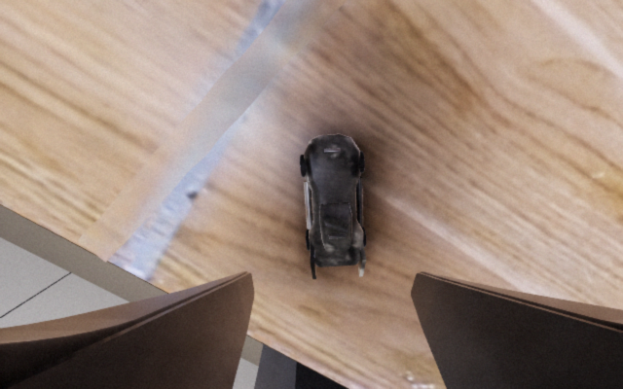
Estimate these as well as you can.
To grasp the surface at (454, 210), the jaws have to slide right.
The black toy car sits 3.1 centimeters from the gripper's fingertips.
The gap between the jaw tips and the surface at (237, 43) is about 10.9 centimeters.
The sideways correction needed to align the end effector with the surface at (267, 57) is 2.8 centimeters left.
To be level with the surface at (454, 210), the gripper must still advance 5.2 centimeters.
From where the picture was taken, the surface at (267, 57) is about 12.9 centimeters away.
